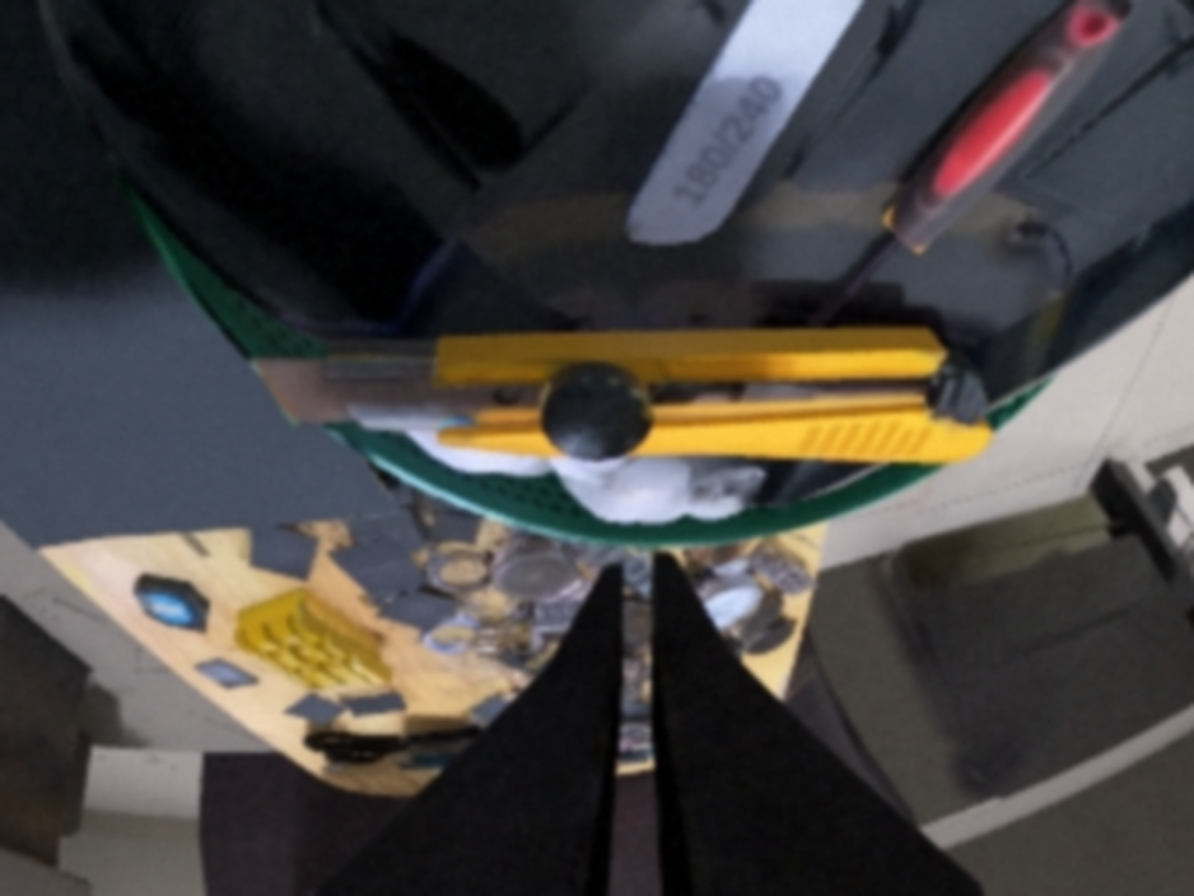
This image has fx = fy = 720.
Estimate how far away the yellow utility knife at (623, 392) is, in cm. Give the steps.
Physical size ~ 2.9 cm
Edge pixels: (623, 332), (623, 457)
Size in pixels = 457 - 332 = 125 px
Depth = focal length * physical size / size in pixels = 720 * 2.9 / 125 = 16.7 cm
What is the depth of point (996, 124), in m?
0.145
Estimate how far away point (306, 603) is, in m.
0.309
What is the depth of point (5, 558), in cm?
31.8
